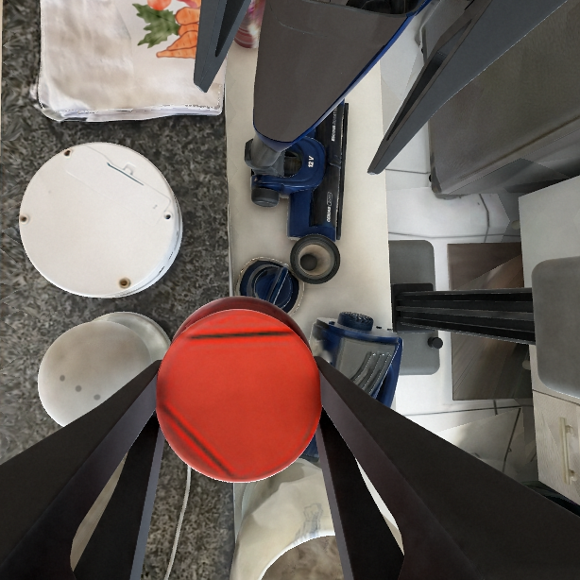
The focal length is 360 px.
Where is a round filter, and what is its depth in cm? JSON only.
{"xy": [313, 255], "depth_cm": 54.6}
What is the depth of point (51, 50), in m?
0.391
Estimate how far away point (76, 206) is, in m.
0.351
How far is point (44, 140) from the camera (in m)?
0.406
